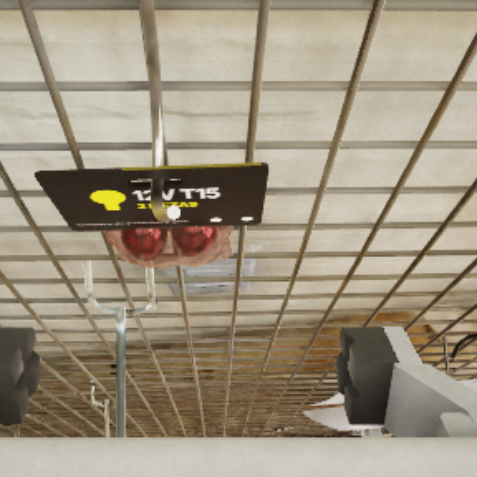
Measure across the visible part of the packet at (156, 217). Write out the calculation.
Real size: about 5.8 cm
Edges: (64, 221), (263, 213)
Size in pixels = sqrt((263 - 64)^2 + (221 - 213)^2) = 199 px
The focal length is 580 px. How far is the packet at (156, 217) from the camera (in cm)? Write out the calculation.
Distance = focal length * real size / size in pixels = 580 * 5.8 / 199 = 16.9 cm
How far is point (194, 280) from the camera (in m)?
0.251
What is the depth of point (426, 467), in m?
0.088
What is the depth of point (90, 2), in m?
0.119
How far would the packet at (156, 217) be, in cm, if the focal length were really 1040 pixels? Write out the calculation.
Distance = focal length * real size / size in pixels = 1040 * 5.8 / 199 = 30.3 cm
